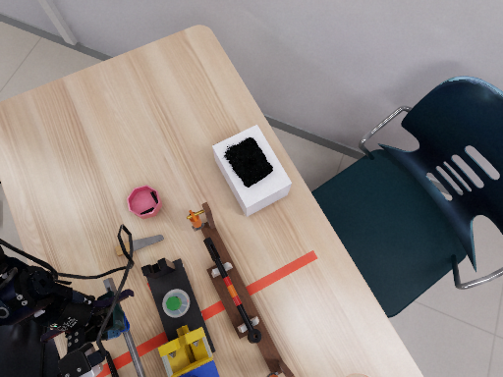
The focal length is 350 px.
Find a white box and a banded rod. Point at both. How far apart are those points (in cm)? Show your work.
White box: pixel (257, 199), depth ≈ 69.0 cm
Banded rod: pixel (218, 263), depth ≈ 66.3 cm
Offset across the image ≈ 14.3 cm
Depth offset = 69.0 − 66.3 = 2.7 cm
Distance = √(offset across the image² + depth offset²) = √(14.3² + 2.7²) = 14.6 cm
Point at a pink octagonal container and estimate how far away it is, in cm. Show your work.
Location: (137, 200)
Edge pixels: (130, 192), (158, 211)
Span in pixels = √((158 − 130)² + (211 − 192)²) = 34 px
True span ≈ 7.2 cm
Depth = focal length × true span ÷ span in pixels = 350 × 7.2 ÷ 34 = 74.1 cm
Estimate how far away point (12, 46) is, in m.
1.707
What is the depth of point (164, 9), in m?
1.200
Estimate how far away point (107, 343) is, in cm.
67.0
